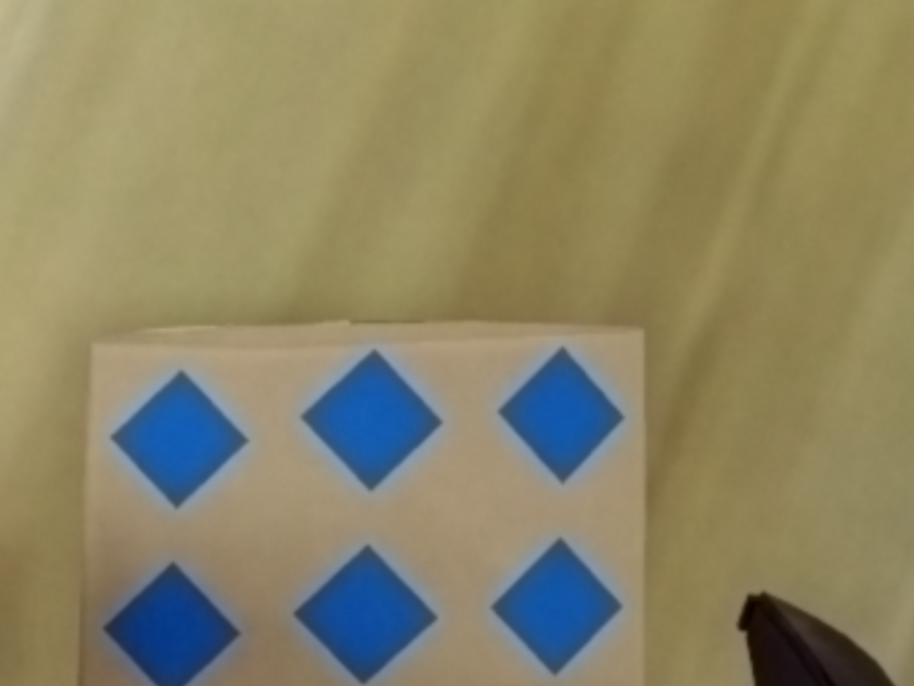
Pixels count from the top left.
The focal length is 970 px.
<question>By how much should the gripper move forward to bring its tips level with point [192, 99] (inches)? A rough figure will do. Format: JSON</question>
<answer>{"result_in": 3}</answer>
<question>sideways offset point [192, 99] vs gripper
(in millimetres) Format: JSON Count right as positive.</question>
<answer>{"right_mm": -26}</answer>
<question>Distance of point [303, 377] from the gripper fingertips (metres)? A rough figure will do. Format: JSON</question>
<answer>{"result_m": 0.03}</answer>
